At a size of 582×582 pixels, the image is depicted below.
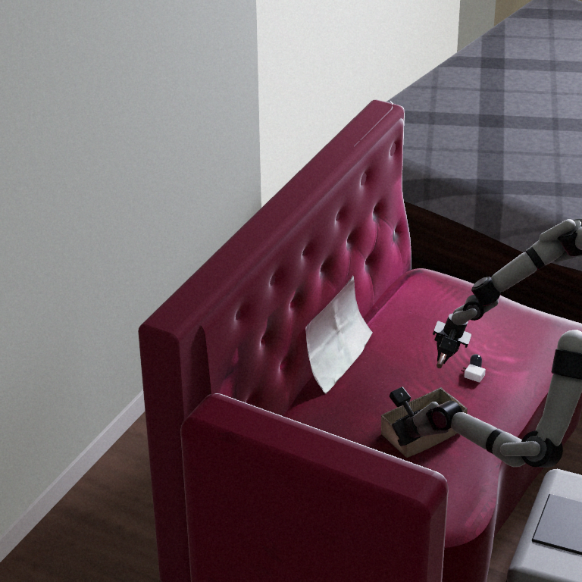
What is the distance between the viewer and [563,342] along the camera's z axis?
3.70 metres

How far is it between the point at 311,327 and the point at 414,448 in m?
0.46

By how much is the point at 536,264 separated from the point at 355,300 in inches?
24.30

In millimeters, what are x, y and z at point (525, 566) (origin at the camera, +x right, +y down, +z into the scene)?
(641, 752, 4178)

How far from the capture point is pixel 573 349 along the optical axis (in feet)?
12.09

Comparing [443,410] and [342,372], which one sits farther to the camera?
[342,372]

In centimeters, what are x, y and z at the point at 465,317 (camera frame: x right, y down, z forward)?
(47.9, 7.4, 419.9)

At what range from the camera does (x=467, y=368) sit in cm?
442.0

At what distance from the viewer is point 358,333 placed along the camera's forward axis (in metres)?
4.52

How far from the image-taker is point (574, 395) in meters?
3.70

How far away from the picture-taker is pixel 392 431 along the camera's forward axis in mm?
4171

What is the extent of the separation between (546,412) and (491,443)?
17.2 cm

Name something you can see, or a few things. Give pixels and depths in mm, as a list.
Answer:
- creased white paper sheet (330, 342): 4410 mm

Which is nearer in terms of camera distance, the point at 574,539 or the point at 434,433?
the point at 434,433

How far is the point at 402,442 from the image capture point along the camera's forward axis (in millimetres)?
4036

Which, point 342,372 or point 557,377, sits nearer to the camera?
point 557,377

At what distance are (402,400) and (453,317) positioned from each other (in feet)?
1.06

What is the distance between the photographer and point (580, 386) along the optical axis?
369.8cm
